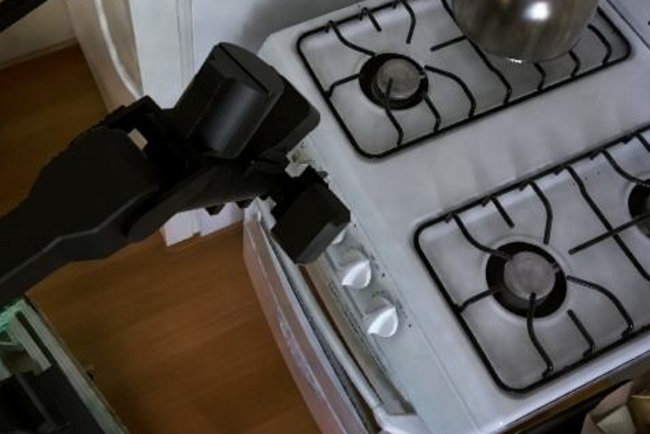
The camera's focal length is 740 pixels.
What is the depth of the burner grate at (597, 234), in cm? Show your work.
Actual size: about 22.7 cm
Edge pixels: (562, 163), (647, 332)
Size in the image = sqrt((647 - 562)^2 + (332 - 163)^2) = 189 px
Distance from the camera = focal length * actual size / size in the image = 740 * 22.7 / 189 = 88.9 cm
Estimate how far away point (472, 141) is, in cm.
101.1
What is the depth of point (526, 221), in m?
0.982
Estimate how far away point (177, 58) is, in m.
1.204
